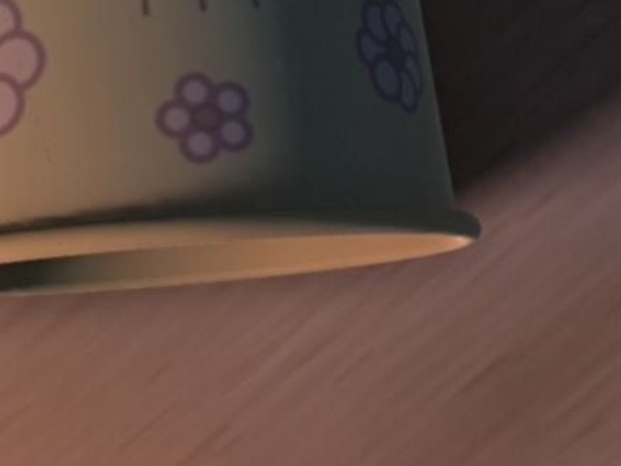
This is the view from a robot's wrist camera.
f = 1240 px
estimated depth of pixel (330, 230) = 11.8 cm
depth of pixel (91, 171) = 11.7 cm
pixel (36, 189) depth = 11.8 cm
